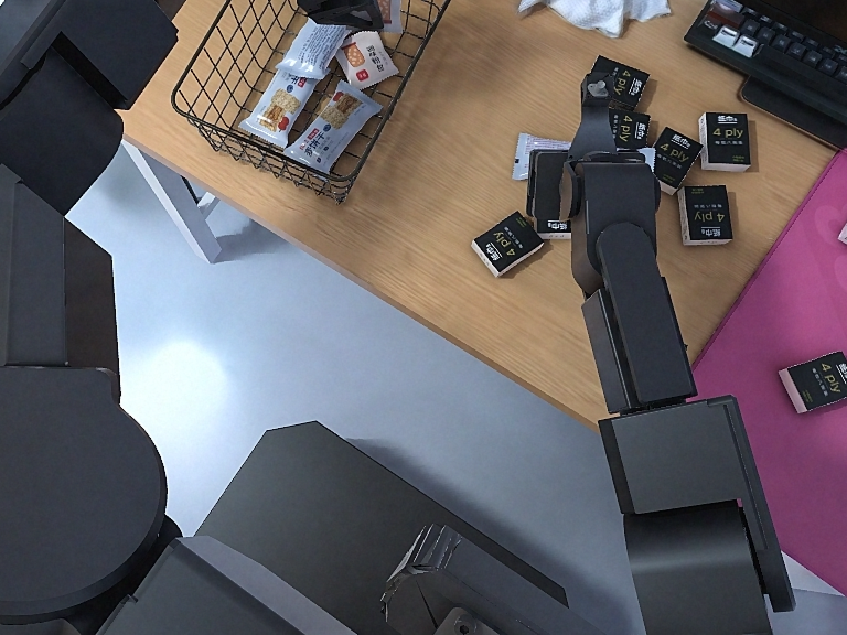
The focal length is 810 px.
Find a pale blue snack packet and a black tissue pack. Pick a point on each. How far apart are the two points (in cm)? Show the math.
Pale blue snack packet: at (333, 131), depth ≈ 93.3 cm
Black tissue pack: at (717, 139), depth ≈ 91.4 cm
Difference across the image ≈ 43.2 cm
Depth difference = 93.3 - 91.4 = 1.9 cm
Straight-line distance = √(difference across the image² + depth difference²) = √(43.2² + 1.9²) = 43.2 cm
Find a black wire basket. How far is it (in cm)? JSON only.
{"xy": [436, 22], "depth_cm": 86.1}
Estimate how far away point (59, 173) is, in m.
0.61
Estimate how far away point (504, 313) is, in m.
0.90
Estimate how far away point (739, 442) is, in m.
0.61
